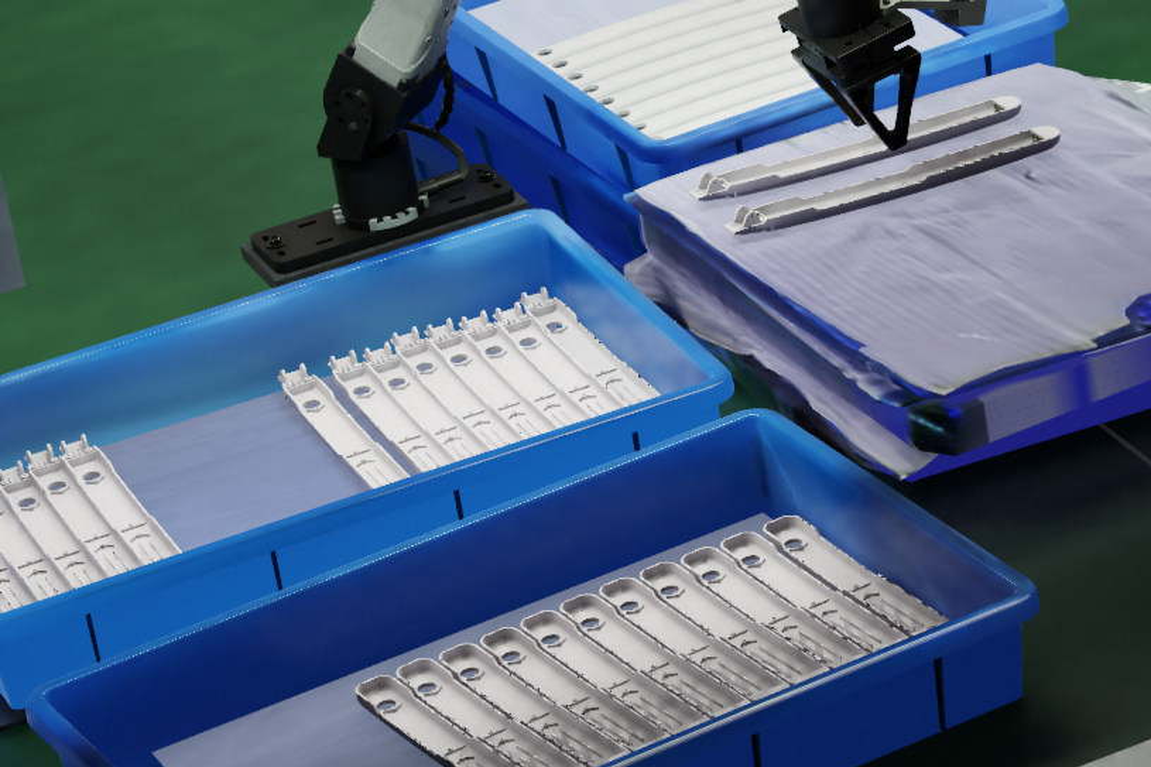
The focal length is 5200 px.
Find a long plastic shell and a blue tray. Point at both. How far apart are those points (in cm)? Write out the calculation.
Long plastic shell: pixel (934, 175), depth ≈ 380.2 cm
Blue tray: pixel (660, 507), depth ≈ 352.9 cm
Difference across the image ≈ 31.4 cm
Depth difference = 380.2 − 352.9 = 27.3 cm
Total distance = √(difference across the image² + depth difference²) = √(31.4² + 27.3²) = 41.6 cm
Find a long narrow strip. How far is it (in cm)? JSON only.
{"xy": [551, 762], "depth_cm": 329.8}
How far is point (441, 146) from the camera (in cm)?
446.3
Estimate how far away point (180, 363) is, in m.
3.823
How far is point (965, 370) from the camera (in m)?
3.508
